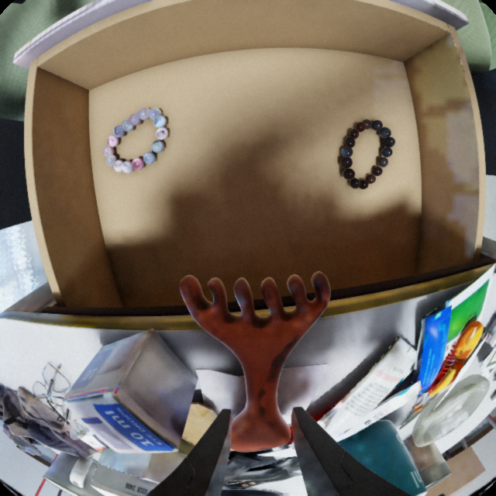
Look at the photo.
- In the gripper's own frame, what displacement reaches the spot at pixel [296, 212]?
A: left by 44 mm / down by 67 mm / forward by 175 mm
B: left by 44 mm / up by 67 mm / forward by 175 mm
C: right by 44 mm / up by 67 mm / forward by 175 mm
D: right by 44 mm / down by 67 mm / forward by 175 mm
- C
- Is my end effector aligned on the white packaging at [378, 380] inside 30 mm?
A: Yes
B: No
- B
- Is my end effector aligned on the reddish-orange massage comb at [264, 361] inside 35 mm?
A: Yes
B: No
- A
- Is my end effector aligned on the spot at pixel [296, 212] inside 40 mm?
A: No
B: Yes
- A
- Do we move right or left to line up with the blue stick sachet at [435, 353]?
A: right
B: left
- A
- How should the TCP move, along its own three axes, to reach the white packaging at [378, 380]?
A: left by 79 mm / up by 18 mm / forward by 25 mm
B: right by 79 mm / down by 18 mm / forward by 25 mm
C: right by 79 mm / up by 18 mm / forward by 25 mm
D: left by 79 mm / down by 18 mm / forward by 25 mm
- B
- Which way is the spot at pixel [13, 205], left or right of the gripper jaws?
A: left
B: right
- A
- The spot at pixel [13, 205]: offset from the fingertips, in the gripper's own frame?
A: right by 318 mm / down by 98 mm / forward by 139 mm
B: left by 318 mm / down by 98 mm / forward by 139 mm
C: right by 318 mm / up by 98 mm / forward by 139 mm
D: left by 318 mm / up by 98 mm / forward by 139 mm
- D
